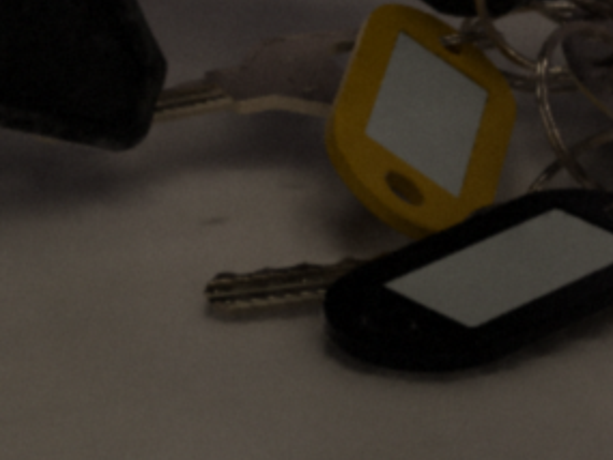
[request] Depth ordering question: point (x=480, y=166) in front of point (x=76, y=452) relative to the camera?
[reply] no
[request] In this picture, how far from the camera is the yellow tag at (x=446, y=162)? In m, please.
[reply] That's 0.440 m.
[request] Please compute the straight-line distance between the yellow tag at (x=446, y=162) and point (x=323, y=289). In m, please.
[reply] About 0.035 m, straight-line.
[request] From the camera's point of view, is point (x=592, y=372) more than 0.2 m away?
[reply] yes
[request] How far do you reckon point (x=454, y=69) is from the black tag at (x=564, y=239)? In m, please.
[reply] Roughly 0.047 m in a straight line.
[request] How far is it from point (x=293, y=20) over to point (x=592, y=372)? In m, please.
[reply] 0.138 m
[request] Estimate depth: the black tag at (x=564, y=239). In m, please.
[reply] About 0.418 m.
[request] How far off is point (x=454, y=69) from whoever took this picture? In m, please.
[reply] About 0.459 m.
